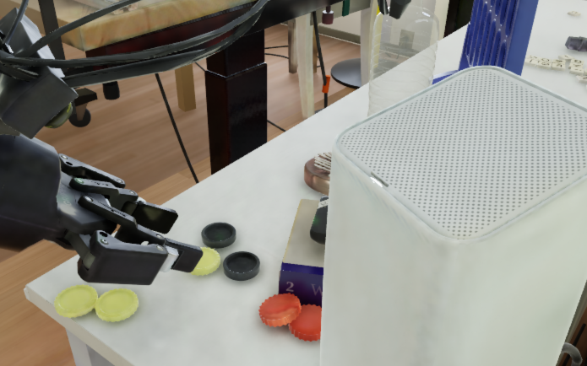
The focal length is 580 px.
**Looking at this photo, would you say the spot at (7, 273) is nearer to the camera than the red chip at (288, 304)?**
No.

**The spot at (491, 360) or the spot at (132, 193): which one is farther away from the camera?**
The spot at (132, 193), by depth.

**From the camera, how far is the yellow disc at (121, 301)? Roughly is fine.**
46 cm from the camera.

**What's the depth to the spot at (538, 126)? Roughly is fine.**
Depth: 27 cm.

